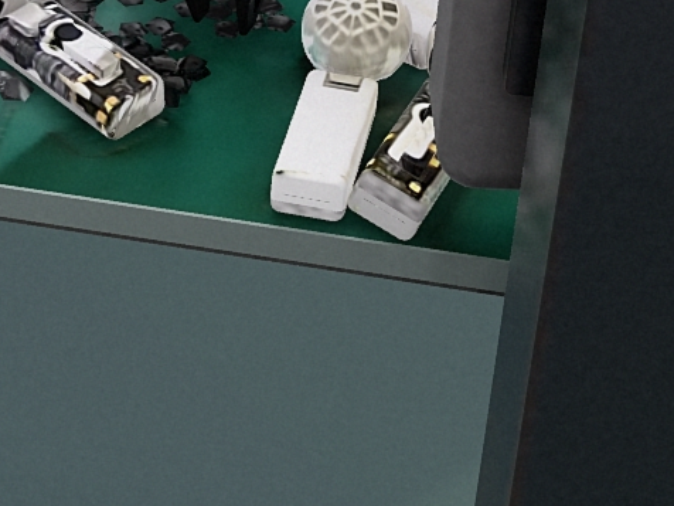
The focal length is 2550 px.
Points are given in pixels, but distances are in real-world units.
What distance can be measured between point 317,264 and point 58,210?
144mm

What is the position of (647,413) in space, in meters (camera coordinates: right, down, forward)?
(0.145, 0.075, 1.194)

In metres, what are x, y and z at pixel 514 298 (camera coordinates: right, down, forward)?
(0.086, 0.022, 1.233)

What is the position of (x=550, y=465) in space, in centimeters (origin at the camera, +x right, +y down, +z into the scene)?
(10.1, 10.1, 121.3)

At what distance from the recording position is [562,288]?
114.2cm

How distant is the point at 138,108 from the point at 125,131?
0.015m

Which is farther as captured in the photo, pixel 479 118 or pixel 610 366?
pixel 479 118

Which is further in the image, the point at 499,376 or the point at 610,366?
the point at 499,376

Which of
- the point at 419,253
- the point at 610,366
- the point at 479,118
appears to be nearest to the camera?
the point at 610,366

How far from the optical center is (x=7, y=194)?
1.386 metres

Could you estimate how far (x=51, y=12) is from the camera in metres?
1.461

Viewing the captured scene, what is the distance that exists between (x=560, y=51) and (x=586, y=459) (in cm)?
21.0

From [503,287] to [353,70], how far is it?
0.161m

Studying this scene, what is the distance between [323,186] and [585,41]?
12.86 inches

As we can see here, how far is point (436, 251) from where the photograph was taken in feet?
4.485

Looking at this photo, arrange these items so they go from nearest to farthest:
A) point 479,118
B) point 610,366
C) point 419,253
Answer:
point 610,366 → point 479,118 → point 419,253

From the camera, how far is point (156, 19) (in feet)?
4.964

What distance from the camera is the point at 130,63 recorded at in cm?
142.9

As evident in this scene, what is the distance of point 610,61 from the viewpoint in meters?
1.063

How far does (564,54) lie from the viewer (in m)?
1.104

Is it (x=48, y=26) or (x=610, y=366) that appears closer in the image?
(x=610, y=366)

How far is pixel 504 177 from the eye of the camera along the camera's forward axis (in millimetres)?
1273

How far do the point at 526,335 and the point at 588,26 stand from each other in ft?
0.635
